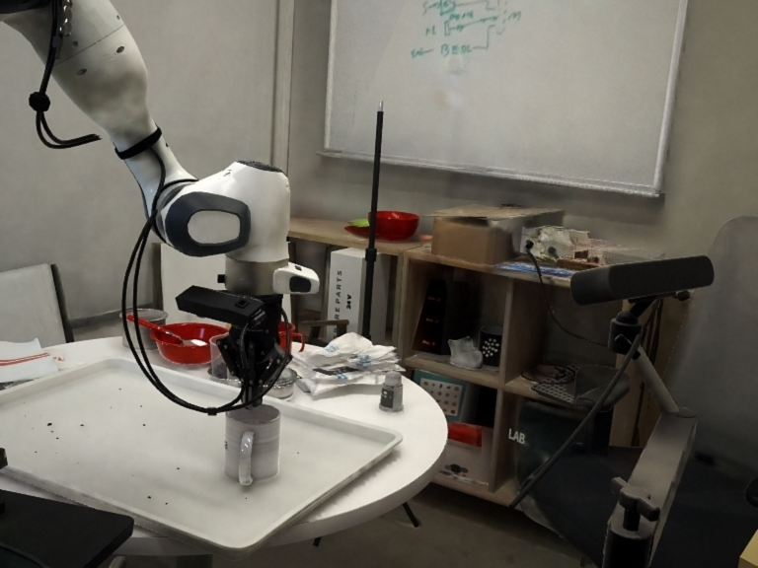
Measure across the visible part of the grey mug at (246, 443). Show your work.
Actual span ≈ 8.1 cm
Edges: (224, 443), (280, 444)
Span in the image = √((280 - 224)² + (444 - 443)²) = 56 px
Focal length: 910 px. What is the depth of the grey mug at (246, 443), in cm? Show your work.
Distance = focal length · actual span / span in the image = 910 · 8.1 / 56 = 131.6 cm
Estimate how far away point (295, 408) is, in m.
1.569
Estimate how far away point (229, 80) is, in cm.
297.2
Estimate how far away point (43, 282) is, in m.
2.393
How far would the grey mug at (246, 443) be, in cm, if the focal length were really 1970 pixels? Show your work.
Distance = focal length · actual span / span in the image = 1970 · 8.1 / 56 = 284.9 cm
